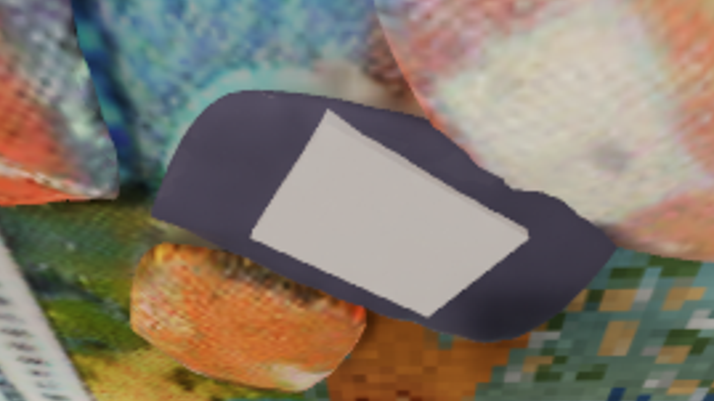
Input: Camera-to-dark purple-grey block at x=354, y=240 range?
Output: 0.062 metres
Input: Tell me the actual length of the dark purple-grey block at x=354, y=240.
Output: 0.054 metres
